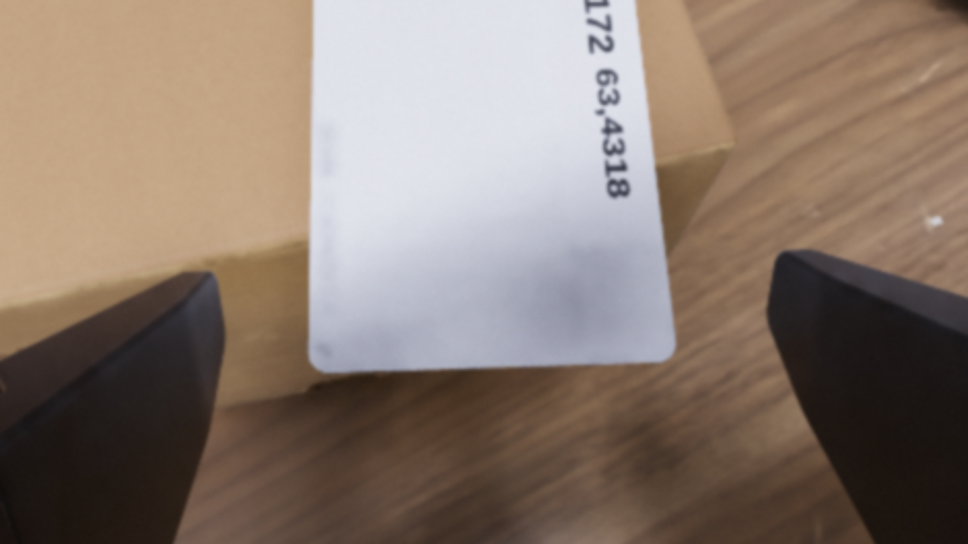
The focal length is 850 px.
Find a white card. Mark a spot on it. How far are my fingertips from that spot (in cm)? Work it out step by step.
Where the fingertips would meet: pixel (496, 300), depth ≈ 11.3 cm
White card: pixel (526, 106), depth ≈ 13.7 cm
Ahead = object depth - fingertip depth = 13.7 - 11.3 = 2.4 cm
Right of the fingertips ≈ 0.6 cm
Down from the fingertips ≈ -3.1 cm
Straight-line distance = √(ahead² + right² + down²) = √(2.4² + 0.6² + (-3.1)²) = 4.0 cm
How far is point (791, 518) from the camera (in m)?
0.204
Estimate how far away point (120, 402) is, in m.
0.081
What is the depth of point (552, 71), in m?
0.139
